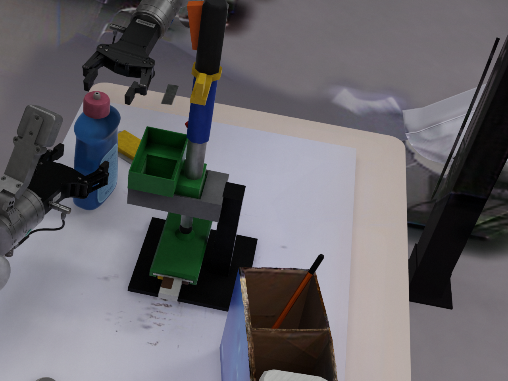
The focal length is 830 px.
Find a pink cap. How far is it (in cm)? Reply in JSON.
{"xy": [93, 107], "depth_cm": 117.3}
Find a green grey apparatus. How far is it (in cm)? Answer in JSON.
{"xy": [158, 150], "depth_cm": 113.9}
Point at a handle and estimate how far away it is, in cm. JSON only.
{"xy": [207, 36], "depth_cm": 95.7}
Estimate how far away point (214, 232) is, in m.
1.274
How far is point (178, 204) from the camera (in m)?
1.108
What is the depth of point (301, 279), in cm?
104.3
